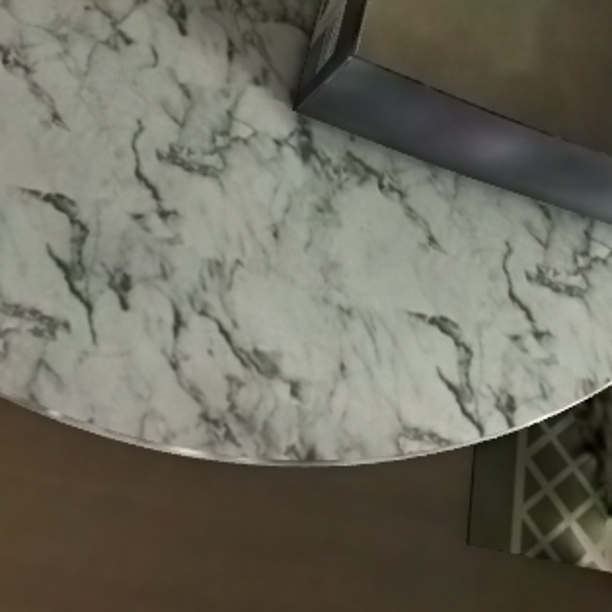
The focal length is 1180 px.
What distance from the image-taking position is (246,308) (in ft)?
2.803

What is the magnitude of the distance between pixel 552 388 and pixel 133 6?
0.426m

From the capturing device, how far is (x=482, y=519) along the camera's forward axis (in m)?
1.688

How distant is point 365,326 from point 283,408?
0.089 meters

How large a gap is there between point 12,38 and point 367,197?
0.291 meters

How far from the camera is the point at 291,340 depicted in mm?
860

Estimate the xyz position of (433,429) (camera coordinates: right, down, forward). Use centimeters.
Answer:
(9.1, 8.8, 88.1)

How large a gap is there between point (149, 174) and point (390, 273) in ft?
0.641

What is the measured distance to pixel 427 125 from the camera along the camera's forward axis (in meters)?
0.862

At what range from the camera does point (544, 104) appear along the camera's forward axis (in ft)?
3.189

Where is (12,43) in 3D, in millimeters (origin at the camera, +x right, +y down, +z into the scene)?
(-214, -192, 839)

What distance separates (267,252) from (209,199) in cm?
5.8

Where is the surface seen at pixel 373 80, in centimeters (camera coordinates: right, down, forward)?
(4.6, -15.5, 81.9)

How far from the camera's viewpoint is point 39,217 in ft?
2.685

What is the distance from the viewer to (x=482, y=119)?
2.729ft

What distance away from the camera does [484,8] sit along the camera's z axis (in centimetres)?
97.5

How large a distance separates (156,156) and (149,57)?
0.260 feet

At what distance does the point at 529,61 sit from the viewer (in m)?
0.977
